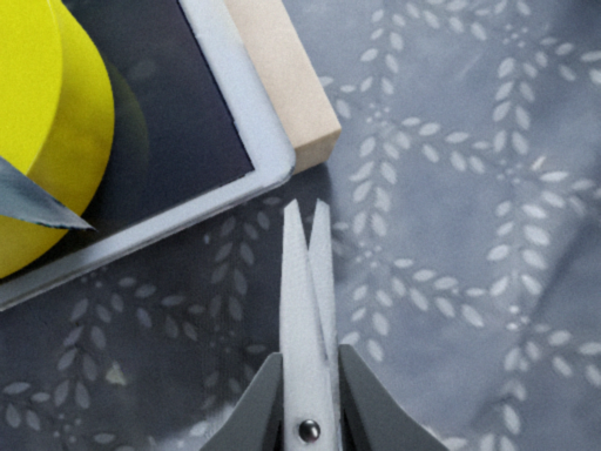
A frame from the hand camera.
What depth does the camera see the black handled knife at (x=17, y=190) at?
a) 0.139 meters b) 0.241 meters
a
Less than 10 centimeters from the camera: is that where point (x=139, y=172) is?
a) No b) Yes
a
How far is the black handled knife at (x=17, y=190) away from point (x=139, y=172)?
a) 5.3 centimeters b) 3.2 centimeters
a
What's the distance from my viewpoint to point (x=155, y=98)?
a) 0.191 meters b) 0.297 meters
a
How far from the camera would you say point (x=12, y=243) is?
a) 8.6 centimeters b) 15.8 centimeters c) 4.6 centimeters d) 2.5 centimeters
b
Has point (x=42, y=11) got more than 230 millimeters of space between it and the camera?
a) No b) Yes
a
